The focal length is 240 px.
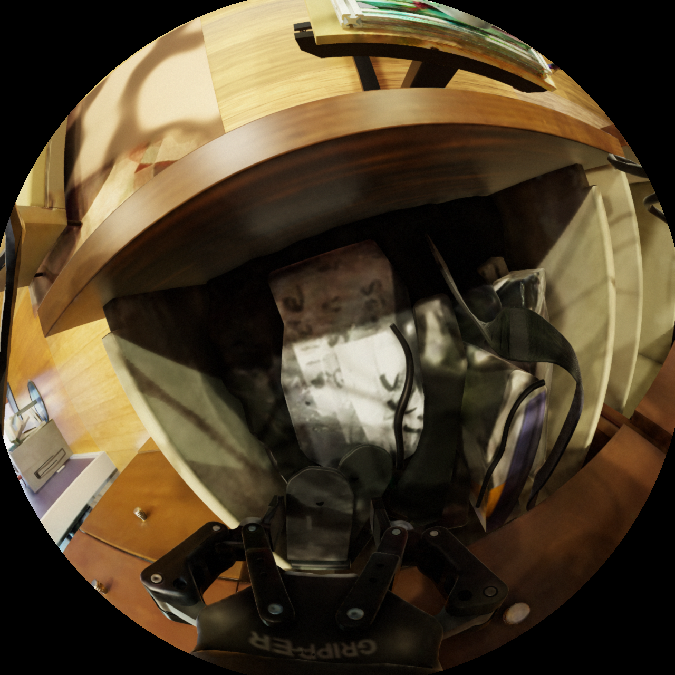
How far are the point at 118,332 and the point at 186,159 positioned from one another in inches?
3.44

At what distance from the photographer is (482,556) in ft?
0.28

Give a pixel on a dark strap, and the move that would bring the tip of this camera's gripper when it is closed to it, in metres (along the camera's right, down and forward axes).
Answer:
(509, 326), offset (0.091, -0.121, -0.041)

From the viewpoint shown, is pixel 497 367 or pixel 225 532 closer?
pixel 225 532

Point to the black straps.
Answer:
(424, 503)

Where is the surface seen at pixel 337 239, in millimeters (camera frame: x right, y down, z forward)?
(0, -73, 169)

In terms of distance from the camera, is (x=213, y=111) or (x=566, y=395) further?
(x=213, y=111)

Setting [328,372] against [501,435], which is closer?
[501,435]

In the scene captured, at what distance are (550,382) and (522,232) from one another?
131 millimetres

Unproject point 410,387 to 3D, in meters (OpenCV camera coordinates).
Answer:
(0.048, 0.033, 0.152)

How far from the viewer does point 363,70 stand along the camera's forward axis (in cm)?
61.7

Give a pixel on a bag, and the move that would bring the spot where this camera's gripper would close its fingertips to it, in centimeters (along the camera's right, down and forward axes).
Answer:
(337, 360), offset (0.7, -10.1, 2.3)

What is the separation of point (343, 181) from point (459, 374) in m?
0.14

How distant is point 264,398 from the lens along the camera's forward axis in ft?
0.54

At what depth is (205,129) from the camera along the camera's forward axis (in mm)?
734

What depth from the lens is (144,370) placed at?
93 mm

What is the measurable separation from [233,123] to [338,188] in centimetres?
126.6

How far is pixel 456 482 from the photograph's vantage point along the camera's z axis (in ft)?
0.51

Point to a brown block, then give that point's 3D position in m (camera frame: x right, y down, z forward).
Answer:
(490, 266), at (0.123, -0.057, 0.161)

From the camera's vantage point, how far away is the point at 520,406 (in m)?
0.10

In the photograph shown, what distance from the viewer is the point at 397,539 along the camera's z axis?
8.4 cm
